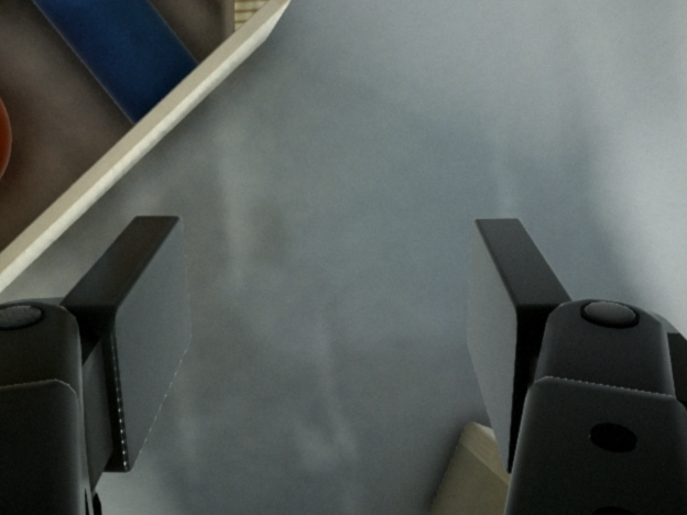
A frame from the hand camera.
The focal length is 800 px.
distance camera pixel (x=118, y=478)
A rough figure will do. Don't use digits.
Eleven inches
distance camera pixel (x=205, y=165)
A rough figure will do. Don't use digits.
Eleven inches
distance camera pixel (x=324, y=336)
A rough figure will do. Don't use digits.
Twelve inches
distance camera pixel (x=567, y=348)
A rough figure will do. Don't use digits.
Three inches
